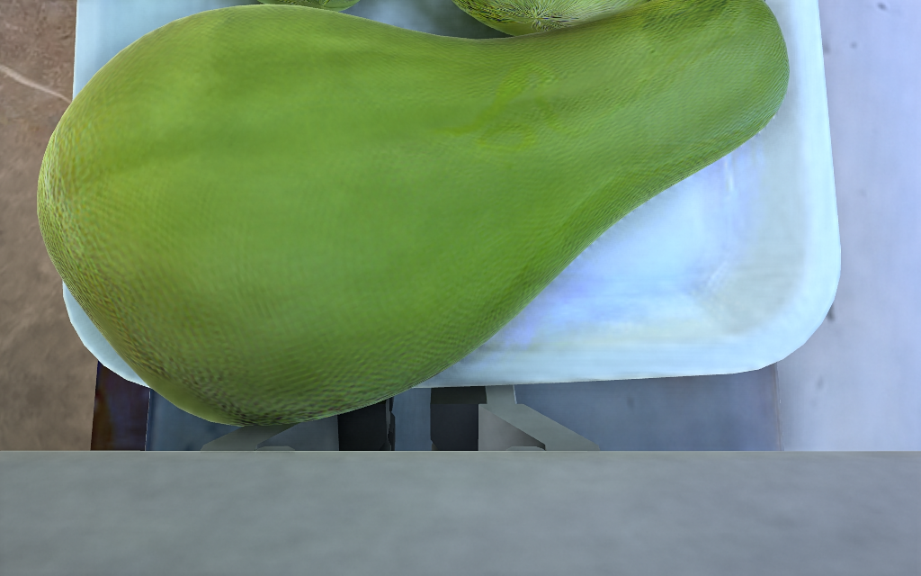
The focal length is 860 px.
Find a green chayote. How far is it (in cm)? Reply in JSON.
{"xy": [269, 150], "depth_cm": 11.5}
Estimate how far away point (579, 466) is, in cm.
10.4
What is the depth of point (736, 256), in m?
0.163
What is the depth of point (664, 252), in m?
0.167
